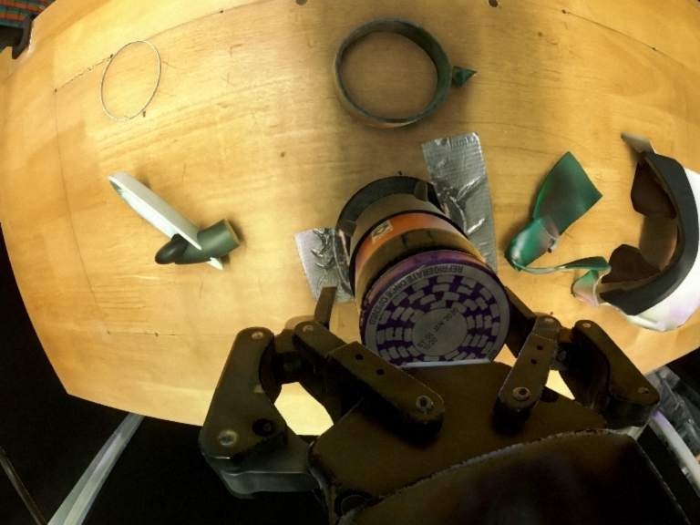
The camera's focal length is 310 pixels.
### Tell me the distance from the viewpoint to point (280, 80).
21 cm

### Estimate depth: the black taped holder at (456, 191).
23 cm

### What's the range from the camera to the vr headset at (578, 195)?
22 cm

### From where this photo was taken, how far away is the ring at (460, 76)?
19 cm

